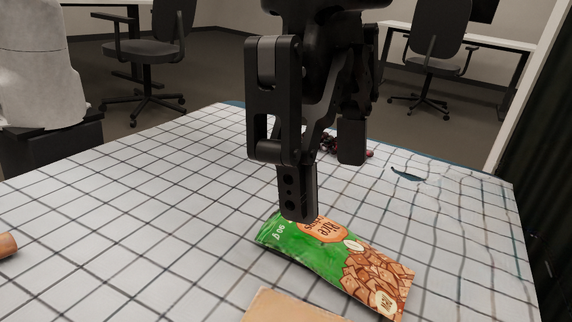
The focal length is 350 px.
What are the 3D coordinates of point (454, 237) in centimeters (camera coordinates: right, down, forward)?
(25.4, 11.5, 53.3)

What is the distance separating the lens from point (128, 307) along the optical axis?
1.165ft

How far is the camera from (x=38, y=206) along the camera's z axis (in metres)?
0.47

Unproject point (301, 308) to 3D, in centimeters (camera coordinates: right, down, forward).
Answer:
(1.6, 15.2, 36.5)

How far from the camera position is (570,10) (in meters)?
0.74

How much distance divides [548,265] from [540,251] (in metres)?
0.03

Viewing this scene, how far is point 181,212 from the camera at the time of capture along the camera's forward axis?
1.650ft

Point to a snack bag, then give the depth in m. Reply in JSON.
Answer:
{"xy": [381, 276], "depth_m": 0.406}

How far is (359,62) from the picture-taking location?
0.706 feet

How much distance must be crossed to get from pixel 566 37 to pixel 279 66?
0.88 meters

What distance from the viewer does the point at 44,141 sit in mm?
657

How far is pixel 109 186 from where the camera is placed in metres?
0.54

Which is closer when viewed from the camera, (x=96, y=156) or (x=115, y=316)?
(x=115, y=316)

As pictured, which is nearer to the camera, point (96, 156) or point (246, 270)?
point (246, 270)

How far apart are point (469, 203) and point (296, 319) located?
0.43 meters

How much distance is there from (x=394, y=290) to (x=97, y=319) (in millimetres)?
309

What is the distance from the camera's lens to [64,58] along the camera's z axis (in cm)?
65.9

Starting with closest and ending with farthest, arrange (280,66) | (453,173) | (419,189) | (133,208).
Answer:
(280,66)
(133,208)
(419,189)
(453,173)
